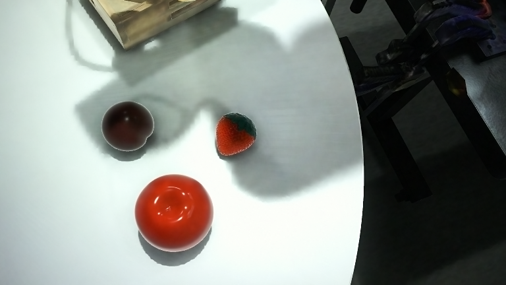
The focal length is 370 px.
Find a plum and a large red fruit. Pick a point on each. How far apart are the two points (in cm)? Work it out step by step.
Plum: at (138, 120), depth ≈ 37.7 cm
Large red fruit: at (166, 220), depth ≈ 32.2 cm
Offset in the image plane ≈ 10.0 cm
Depth offset = 37.7 − 32.2 = 5.5 cm
Distance = √(offset in the image plane² + depth offset²) = √(10.0² + 5.5²) = 11.4 cm
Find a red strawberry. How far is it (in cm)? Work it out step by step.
Position in the image: (236, 132)
Edge pixels: (216, 138), (254, 125)
Span in the image = √((254 − 216)² + (138 − 125)²) = 40 px
Real span ≈ 4.4 cm
Distance = focal length × real span / span in the image = 370 × 4.4 / 40 = 40.7 cm
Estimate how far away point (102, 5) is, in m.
0.405
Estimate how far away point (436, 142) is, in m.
1.271
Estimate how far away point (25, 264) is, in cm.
36.3
